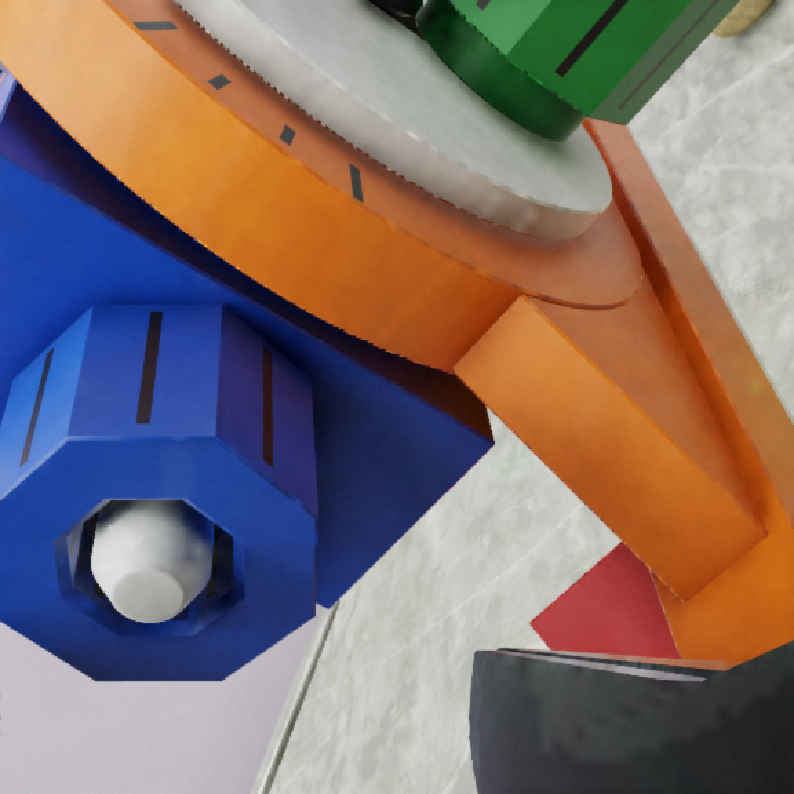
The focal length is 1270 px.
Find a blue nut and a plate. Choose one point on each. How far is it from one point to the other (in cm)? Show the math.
Blue nut: at (241, 428), depth ≈ 11.0 cm
Plate: at (356, 50), depth ≈ 12.8 cm
Gap in the image plane ≈ 3.9 cm
Depth gap = 12.8 - 11.0 = 1.8 cm
Distance = √(gap in the image plane² + depth gap²) = √(3.9² + 1.8²) = 4.3 cm
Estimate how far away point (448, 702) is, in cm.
45.4
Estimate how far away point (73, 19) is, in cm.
11.3
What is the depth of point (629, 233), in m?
0.16
